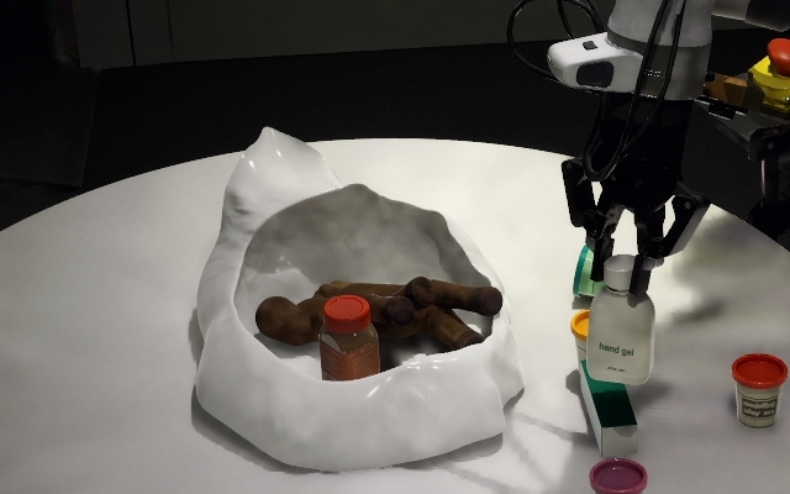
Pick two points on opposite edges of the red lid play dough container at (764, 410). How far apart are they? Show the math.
Physical size ≈ 3.9 cm
Opposite edges: (736, 405), (780, 406)
Size in pixels = √((780 - 736)² + (406 - 405)²) = 44 px
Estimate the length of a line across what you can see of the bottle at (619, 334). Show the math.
Physical size ≈ 5.8 cm
Opposite edges: (587, 333), (654, 337)
Size in pixels = √((654 - 587)² + (337 - 333)²) = 67 px
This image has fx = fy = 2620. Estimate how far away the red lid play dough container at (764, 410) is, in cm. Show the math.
Depth = focal length × physical size / size in pixels = 2620 × 3.9 / 44 = 232.2 cm
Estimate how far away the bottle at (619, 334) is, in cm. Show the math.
Depth = focal length × physical size / size in pixels = 2620 × 5.8 / 67 = 226.8 cm
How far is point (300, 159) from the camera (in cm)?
260.5
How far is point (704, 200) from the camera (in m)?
2.210
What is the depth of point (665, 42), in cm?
215.5
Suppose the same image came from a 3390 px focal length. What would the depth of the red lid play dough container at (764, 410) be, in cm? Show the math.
Depth = focal length × physical size / size in pixels = 3390 × 3.9 / 44 = 300.5 cm
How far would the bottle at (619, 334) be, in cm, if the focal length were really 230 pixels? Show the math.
Depth = focal length × physical size / size in pixels = 230 × 5.8 / 67 = 19.9 cm
